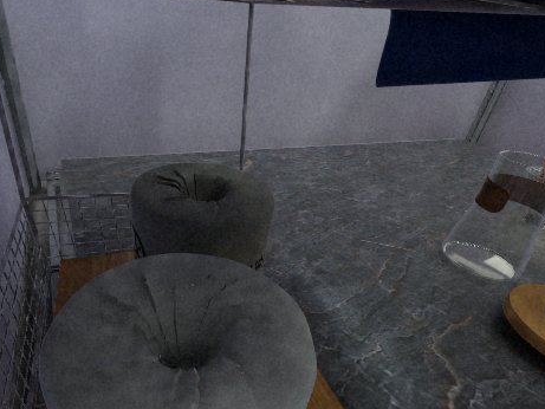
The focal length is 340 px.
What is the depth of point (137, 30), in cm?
55.9
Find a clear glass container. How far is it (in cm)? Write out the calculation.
Pixel: (511, 220)
Opposite edges: (472, 274), (542, 156)
Size in pixels = √((542 - 472)² + (274 - 156)²) = 137 px
Physical size ≈ 15.3 cm
Depth = focal length · physical size / size in pixels = 340 · 15.3 / 137 = 38.0 cm
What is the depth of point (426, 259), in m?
0.429
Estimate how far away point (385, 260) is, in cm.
41.8
